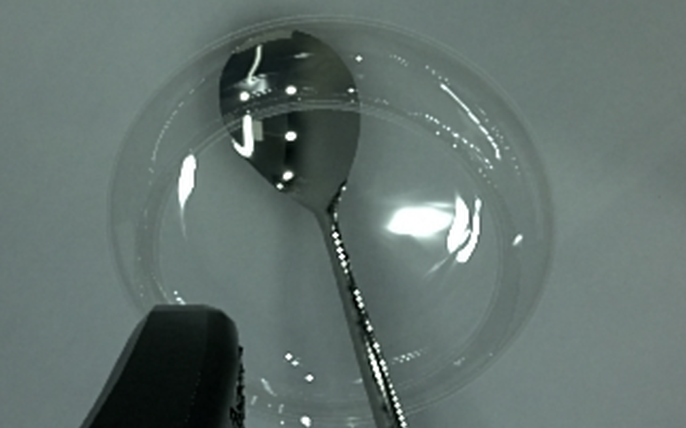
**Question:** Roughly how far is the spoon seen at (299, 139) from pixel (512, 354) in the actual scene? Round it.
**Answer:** About 3 inches.

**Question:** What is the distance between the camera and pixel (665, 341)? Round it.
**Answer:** About 15 inches.

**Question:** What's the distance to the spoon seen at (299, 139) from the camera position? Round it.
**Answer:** About 14 inches.

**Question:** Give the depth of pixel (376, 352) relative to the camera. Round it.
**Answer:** About 14 inches.

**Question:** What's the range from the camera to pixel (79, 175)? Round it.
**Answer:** About 15 inches.

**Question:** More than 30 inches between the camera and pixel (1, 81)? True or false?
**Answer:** False.

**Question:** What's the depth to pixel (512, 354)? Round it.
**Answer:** About 15 inches.

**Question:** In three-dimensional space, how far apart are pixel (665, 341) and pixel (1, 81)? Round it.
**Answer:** About 6 inches.

